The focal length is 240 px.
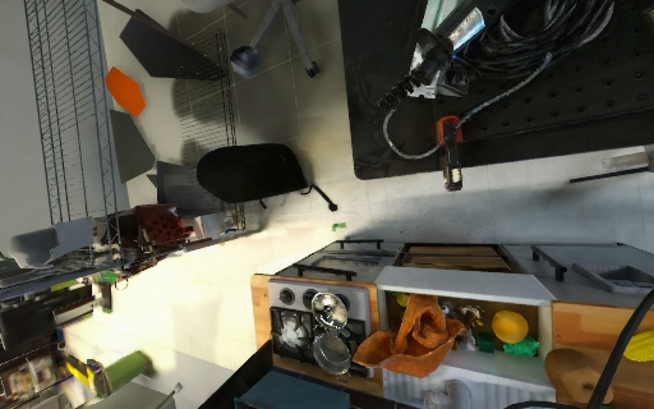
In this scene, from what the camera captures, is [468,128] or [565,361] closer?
[468,128]

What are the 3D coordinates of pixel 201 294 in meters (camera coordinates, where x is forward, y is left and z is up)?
(1.742, 0.895, -0.641)

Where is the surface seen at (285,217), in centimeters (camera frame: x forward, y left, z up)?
(137.7, 23.3, -7.5)

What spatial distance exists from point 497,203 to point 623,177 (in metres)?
0.35

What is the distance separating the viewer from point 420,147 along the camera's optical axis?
0.40 m

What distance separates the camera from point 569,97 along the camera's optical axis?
0.31 metres

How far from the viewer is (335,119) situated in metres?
1.20

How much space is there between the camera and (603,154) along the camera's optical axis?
0.81 metres

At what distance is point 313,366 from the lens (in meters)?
0.68

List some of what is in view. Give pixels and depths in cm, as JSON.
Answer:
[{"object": "steel pan", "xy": [327, 357], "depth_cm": 61.8}, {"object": "steel lid", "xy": [325, 307], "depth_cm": 60.3}, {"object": "dark toy", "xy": [471, 315], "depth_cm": 55.3}, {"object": "orange cloth towel", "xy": [438, 334], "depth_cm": 51.3}]

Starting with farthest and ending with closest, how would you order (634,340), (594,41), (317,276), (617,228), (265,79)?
(265,79)
(617,228)
(317,276)
(634,340)
(594,41)

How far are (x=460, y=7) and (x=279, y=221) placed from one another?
1236 mm

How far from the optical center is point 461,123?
0.34 meters

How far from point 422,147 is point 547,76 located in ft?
0.55

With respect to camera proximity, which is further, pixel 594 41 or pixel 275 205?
pixel 275 205

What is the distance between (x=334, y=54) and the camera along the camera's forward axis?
1177mm

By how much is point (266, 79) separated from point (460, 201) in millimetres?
1165

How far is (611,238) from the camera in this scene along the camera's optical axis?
82.1cm
